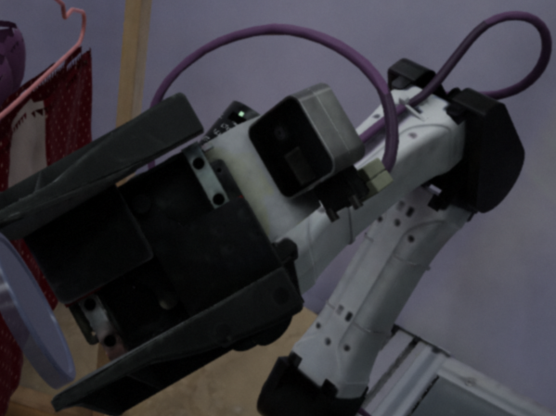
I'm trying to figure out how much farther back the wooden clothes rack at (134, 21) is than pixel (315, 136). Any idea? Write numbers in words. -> Seven inches.
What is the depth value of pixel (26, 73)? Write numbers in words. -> Forty-nine inches.
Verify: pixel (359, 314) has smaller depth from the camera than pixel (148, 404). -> Yep.
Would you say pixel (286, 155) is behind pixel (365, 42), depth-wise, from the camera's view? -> Nope.
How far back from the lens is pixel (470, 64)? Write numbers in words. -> Thirty-three inches.
